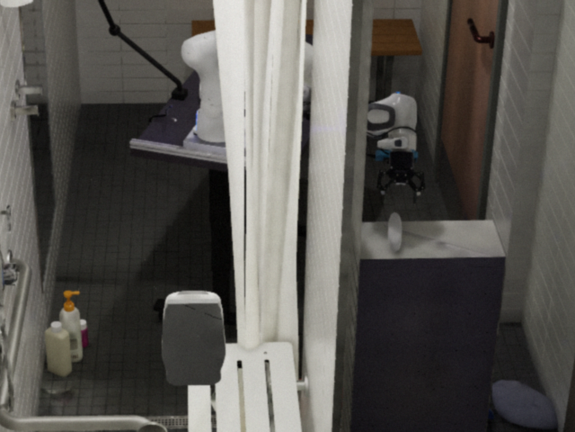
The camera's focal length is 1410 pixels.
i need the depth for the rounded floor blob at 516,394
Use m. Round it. 5.2 metres
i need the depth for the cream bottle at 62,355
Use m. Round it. 5.2 metres
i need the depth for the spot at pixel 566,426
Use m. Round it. 5.2 metres
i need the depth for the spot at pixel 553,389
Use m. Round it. 5.1 metres
